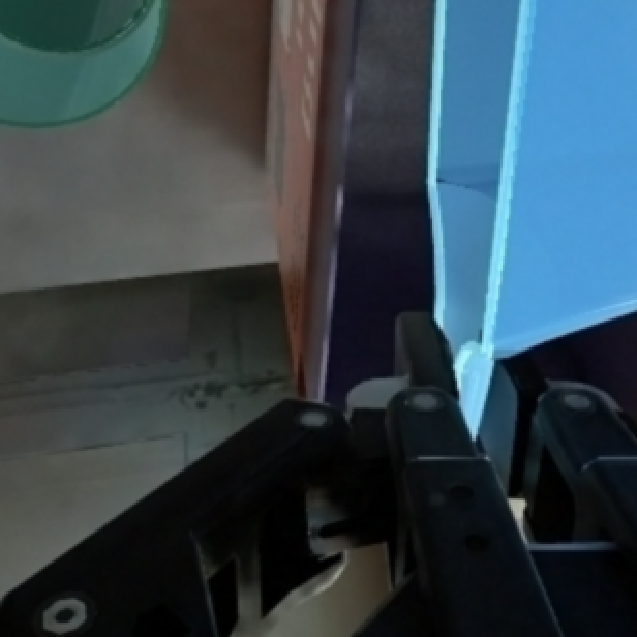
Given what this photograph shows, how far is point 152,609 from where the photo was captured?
0.085 metres

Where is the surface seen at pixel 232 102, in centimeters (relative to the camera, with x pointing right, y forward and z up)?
(-4.5, 39.5, 11.3)

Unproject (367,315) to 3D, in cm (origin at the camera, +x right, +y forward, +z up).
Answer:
(2.0, 31.2, 0.2)

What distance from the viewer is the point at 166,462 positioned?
1.795ft

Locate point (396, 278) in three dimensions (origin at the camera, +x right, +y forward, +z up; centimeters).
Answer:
(3.4, 33.5, 1.8)

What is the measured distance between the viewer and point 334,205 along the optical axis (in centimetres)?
19.5

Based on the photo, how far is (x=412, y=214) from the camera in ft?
1.256

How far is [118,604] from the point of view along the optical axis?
0.085 metres

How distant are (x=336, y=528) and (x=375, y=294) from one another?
207mm

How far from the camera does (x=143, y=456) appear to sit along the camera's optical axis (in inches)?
21.76

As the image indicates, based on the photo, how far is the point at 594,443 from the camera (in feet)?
0.379

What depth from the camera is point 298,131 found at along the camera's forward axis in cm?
26.2

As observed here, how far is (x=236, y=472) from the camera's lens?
4.23 inches
